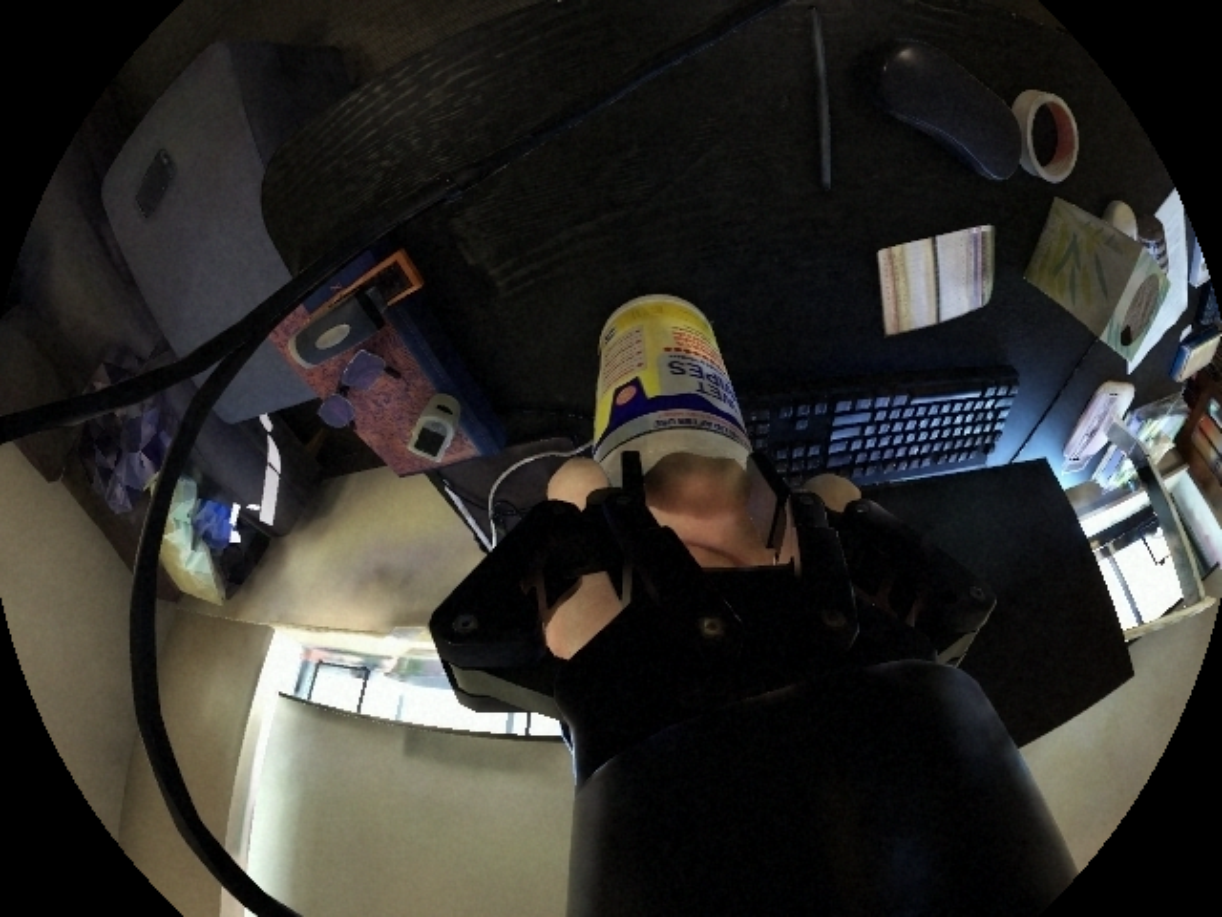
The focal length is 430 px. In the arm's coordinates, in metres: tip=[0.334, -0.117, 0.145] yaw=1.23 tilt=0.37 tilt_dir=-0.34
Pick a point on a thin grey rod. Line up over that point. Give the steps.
Thin grey rod: at (816, 23)
Going straight down, the gripper lands at: (653, 264)
Gap right in the image ≈ 0.116 m
Gap up in the image ≈ 0.226 m
Image right, in the arm's axes = (cos(yaw), sin(yaw)) = (cos(1.23), sin(1.23)) = (0.334, 0.942)
Image up, in the arm's axes = (-sin(yaw), cos(yaw)) = (-0.942, 0.334)
Move = gap right · image right + gap up · image up = 0.116 · (0.334, 0.942) + 0.226 · (-0.942, 0.334) = (-0.174, 0.185) m
Target = tip + move = (0.334, -0.117) + (-0.174, 0.185) = (0.160, 0.068) m
Distance to move = √((-0.174)² + 0.185²) = 0.254 m
Lined up before moving (within 0.02 m)? 0.254 ≥ 0.02, so no
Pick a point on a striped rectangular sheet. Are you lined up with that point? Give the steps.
Striped rectangular sheet: at (953, 276)
Going straight down, the gripper lands at: (653, 264)
Gap right in the image ≈ 0.310 m
Gap up in the image ≈ 0.032 m, ignoring height (the point only appears below the landing spot because of the viewpoint)
Image right, in the arm's axes = (cos(yaw), sin(yaw)) = (cos(1.23), sin(1.23)) = (0.334, 0.942)
Image up, in the arm's axes = (-sin(yaw), cos(yaw)) = (-0.942, 0.334)
Move = gap right · image right + gap up · image up = 0.310 · (0.334, 0.942) + 0.032 · (-0.942, 0.334) = (0.073, 0.303) m
Target = tip + move = (0.334, -0.117) + (0.073, 0.303) = (0.407, 0.186) m
Distance to move = √(0.073² + 0.303²) = 0.312 m
Lined up (within 0.02 m)? 0.312 ≥ 0.02, so no
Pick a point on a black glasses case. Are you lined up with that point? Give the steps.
Black glasses case: at (921, 102)
Going straight down, the gripper lands at: (653, 264)
Gap right in the image ≈ 0.194 m
Gap up in the image ≈ 0.181 m
Image right, in the arm's axes = (cos(yaw), sin(yaw)) = (cos(1.23), sin(1.23)) = (0.334, 0.942)
Image up, in the arm's axes = (-sin(yaw), cos(yaw)) = (-0.942, 0.334)
Move = gap right · image right + gap up · image up = 0.194 · (0.334, 0.942) + 0.181 · (-0.942, 0.334) = (-0.106, 0.243) m
Target = tip + move = (0.334, -0.117) + (-0.106, 0.243) = (0.228, 0.126) m
Distance to move = √((-0.106)² + 0.243²) = 0.265 m
Lined up (within 0.02 m)? 0.265 ≥ 0.02, so no
